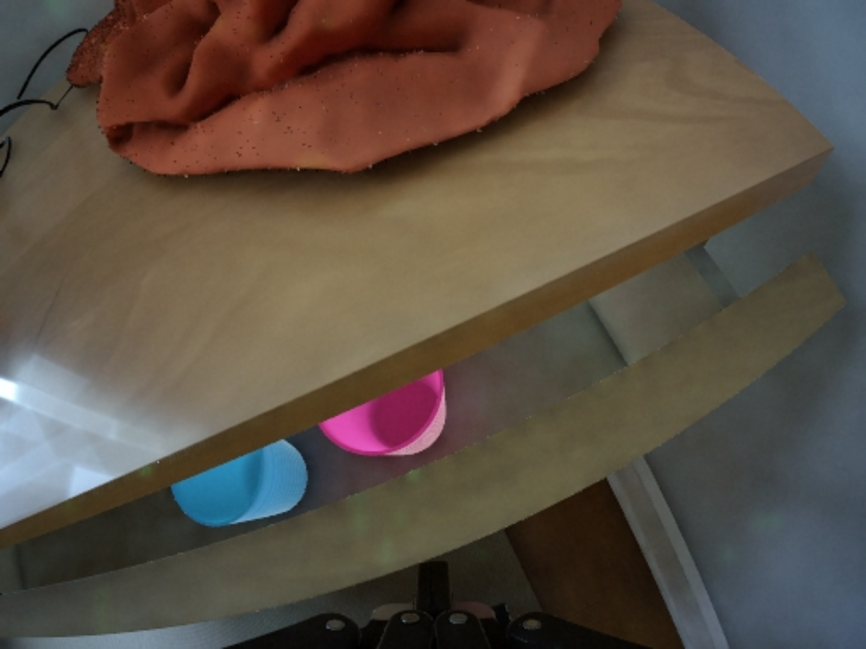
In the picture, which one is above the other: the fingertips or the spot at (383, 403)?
The spot at (383, 403)
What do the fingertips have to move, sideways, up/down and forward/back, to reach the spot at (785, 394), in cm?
Right 26.2 cm, then up 5.1 cm, then forward 10.0 cm
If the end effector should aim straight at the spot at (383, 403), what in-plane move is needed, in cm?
Left 3.7 cm, then up 5.1 cm
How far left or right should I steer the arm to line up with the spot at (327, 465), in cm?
Left 7.9 cm
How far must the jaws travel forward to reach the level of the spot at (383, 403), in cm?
17.1 cm
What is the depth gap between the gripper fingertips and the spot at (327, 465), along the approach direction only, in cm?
16.7 cm
